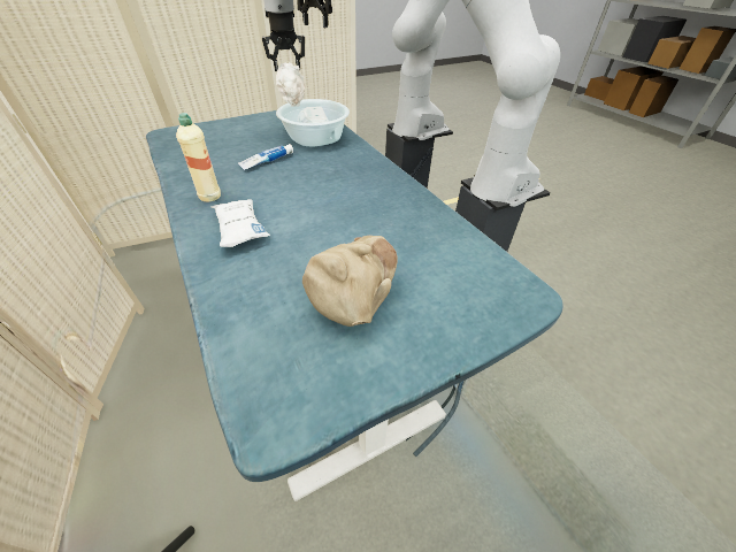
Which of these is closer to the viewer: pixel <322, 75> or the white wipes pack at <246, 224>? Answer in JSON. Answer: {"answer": "white wipes pack at <246, 224>"}
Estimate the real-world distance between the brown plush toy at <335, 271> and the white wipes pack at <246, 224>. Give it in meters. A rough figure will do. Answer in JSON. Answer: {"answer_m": 0.4}
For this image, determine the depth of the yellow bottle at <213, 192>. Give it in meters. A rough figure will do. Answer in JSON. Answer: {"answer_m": 1.0}
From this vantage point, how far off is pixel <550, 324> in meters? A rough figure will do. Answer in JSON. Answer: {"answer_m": 0.7}
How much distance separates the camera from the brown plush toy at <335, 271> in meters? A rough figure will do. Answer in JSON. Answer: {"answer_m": 0.6}
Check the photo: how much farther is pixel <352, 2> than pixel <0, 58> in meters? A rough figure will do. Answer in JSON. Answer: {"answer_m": 0.5}
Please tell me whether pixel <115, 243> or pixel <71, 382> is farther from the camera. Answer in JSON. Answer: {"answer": "pixel <115, 243>"}
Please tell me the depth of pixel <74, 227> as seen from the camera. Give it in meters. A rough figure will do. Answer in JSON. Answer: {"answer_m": 1.3}
